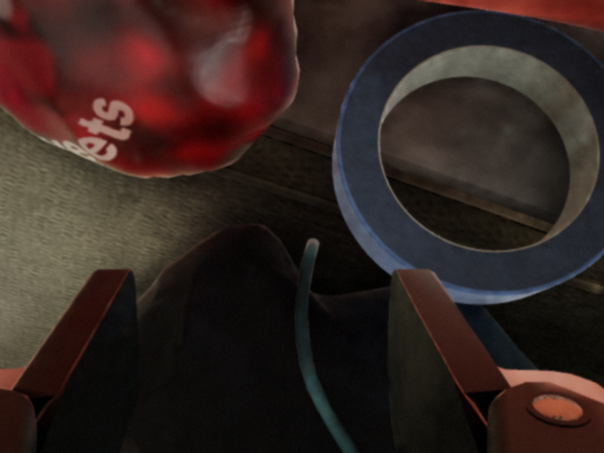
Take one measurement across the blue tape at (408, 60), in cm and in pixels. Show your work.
Real size ≈ 10.8 cm
Edges: (481, 10), (481, 304)
Size in the image = 304 − 10 = 294 px
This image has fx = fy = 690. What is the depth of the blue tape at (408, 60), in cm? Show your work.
Distance = focal length × real size ÷ size in the image = 690 × 10.8 ÷ 294 = 25.3 cm
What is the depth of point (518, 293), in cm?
22.8
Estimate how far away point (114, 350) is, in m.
0.09
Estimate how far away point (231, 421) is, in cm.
25.5
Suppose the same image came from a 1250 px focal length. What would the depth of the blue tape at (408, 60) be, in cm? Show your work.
Distance = focal length × real size ÷ size in the image = 1250 × 10.8 ÷ 294 = 45.9 cm
